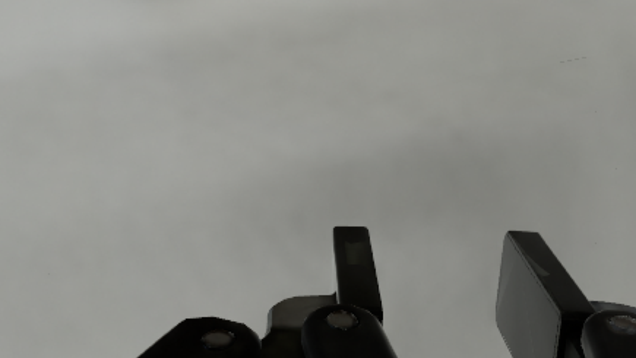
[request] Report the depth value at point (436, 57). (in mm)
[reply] 380 mm.
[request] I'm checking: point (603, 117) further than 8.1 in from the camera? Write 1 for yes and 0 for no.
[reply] 1
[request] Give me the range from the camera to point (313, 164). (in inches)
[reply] 15.1 in.
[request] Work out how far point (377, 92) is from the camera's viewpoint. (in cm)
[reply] 38.3 cm.
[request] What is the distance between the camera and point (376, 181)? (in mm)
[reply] 376 mm.
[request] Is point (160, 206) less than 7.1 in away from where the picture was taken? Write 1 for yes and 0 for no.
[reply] 0
